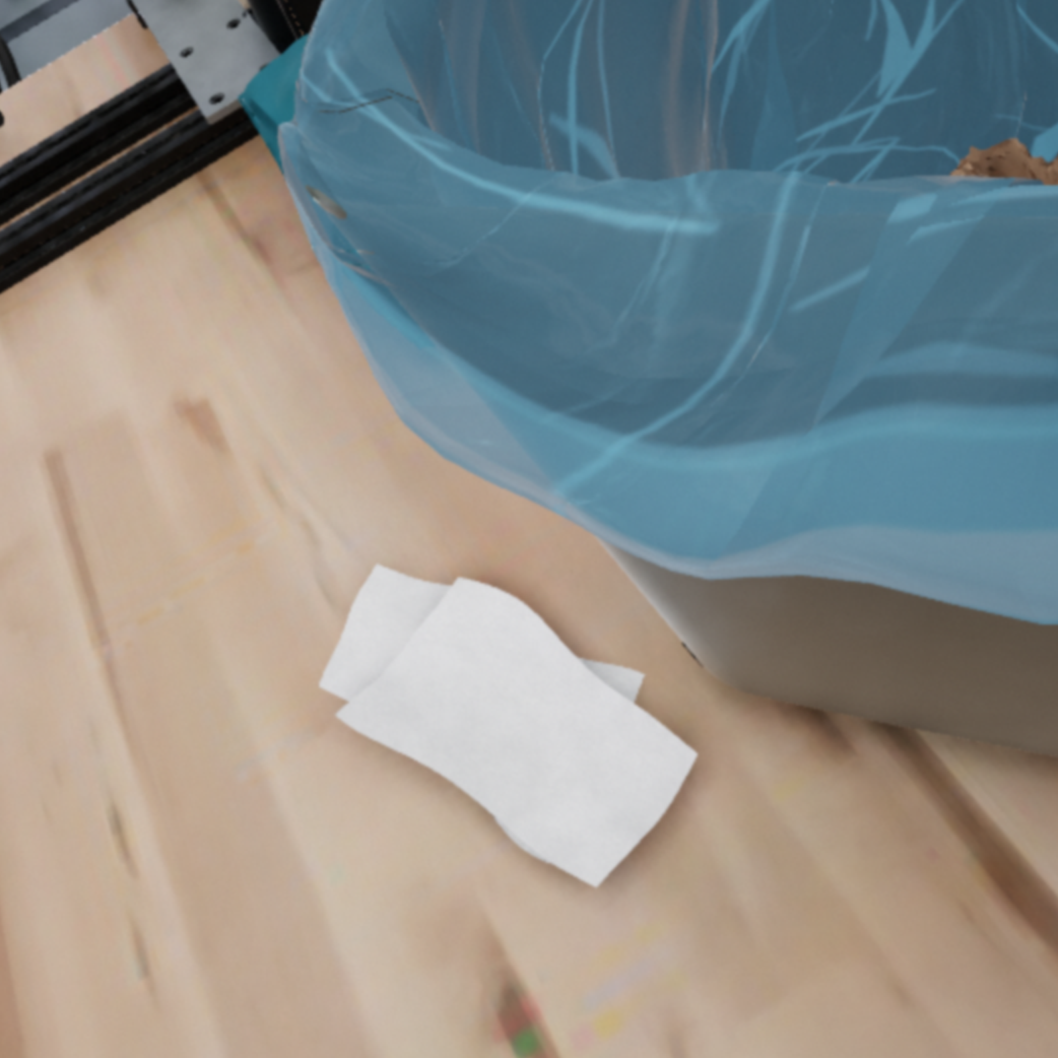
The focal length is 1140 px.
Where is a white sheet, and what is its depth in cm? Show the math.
Location: (562, 794)
Edge pixels: (471, 797), (584, 666)
Apparent size = √((584 − 471)² + (797 − 666)²) = 173 px
Actual size ≈ 5.4 cm
Depth = focal length × actual size ÷ apparent size = 1140 × 5.4 ÷ 173 = 35.6 cm
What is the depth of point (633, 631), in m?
0.367
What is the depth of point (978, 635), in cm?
24.0
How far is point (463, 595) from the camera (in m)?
0.380
